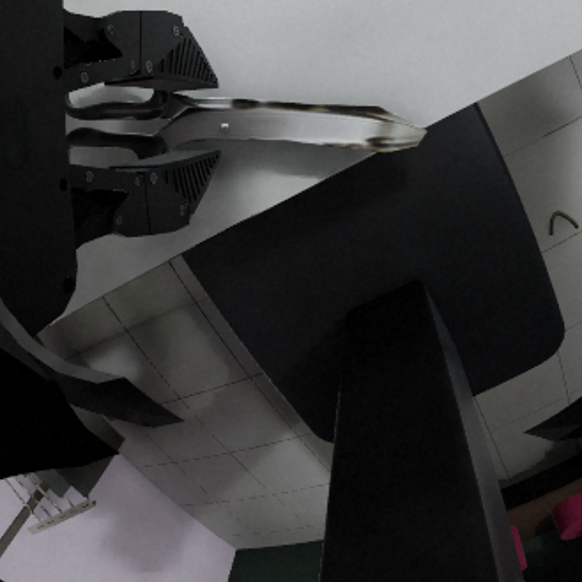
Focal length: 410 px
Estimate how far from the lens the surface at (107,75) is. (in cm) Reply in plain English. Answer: In this image, the depth of the surface at (107,75) is roughly 10 centimeters.
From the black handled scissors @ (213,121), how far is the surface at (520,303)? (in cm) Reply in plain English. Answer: distance from the black handled scissors @ (213,121) to the surface at (520,303) is roughly 66 centimeters
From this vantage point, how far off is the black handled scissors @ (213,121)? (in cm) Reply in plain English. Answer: The estimated depth of the black handled scissors @ (213,121) from the camera is 19 centimeters.
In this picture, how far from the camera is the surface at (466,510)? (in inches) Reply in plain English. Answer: From where the picture was taken, the surface at (466,510) is about 11 inches away.
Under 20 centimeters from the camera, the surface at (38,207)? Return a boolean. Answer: True
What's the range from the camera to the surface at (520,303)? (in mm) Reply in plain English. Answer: From the viewpoint of this photo, the surface at (520,303) is 655 millimeters away.
